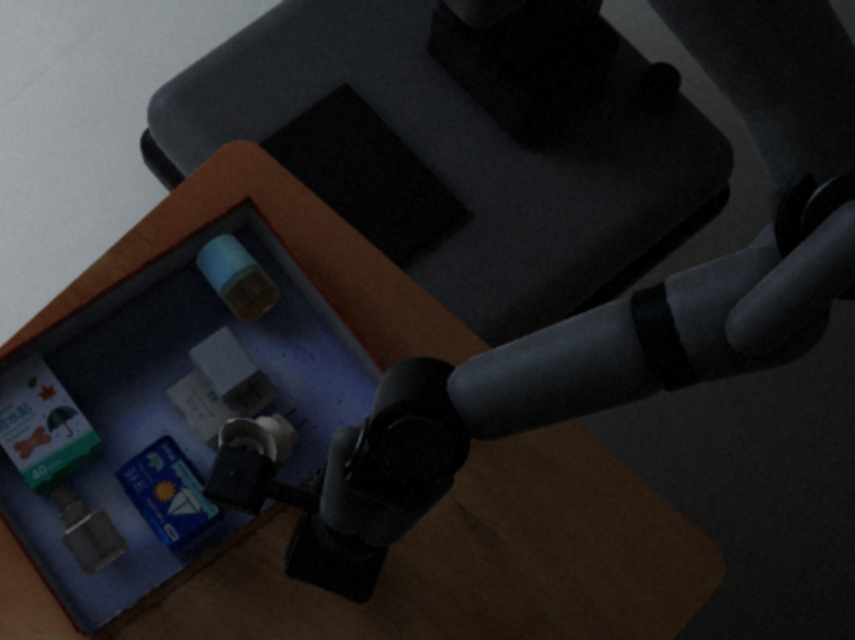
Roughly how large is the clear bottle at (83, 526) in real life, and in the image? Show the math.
Physical size ≈ 5.7 cm
Edges: (68, 504), (109, 563)
Apparent size = √((109 − 68)² + (563 − 504)²) = 72 px
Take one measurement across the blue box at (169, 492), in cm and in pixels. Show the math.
Physical size ≈ 8.6 cm
Edges: (140, 452), (203, 539)
Apparent size = √((203 − 140)² + (539 − 452)²) = 107 px
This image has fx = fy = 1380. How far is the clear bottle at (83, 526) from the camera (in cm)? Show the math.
Distance from the camera = focal length × physical size ÷ apparent size = 1380 × 5.7 ÷ 72 = 109.2 cm
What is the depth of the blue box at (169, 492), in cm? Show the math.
Distance from the camera = focal length × physical size ÷ apparent size = 1380 × 8.6 ÷ 107 = 110.9 cm
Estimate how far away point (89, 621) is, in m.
1.097
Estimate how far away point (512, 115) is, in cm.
141.4
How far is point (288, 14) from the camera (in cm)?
150.2
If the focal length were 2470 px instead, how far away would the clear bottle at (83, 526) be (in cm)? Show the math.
Distance from the camera = focal length × physical size ÷ apparent size = 2470 × 5.7 ÷ 72 = 195.5 cm
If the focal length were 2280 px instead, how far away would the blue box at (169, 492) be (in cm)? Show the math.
Distance from the camera = focal length × physical size ÷ apparent size = 2280 × 8.6 ÷ 107 = 183.3 cm
